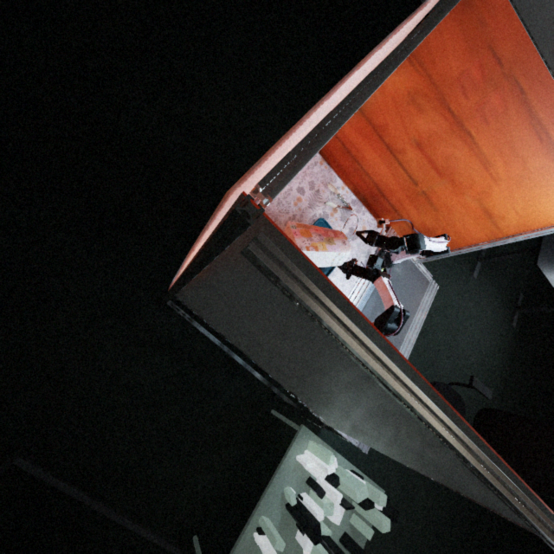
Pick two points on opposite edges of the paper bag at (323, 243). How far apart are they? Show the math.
Actual size ≈ 20.8 cm
Edge pixels: (321, 226), (326, 267)
Size in pixels = √((326 - 321)² + (267 - 226)²) = 41 px
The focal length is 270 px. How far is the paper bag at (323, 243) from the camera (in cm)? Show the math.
Distance = focal length × actual size / size in pixels = 270 × 20.8 / 41 = 137.0 cm
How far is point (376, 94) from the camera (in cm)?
130.2
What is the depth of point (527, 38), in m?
0.918
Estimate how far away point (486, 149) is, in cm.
121.6
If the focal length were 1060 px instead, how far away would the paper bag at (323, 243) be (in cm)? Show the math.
Distance = focal length × actual size / size in pixels = 1060 × 20.8 / 41 = 537.8 cm
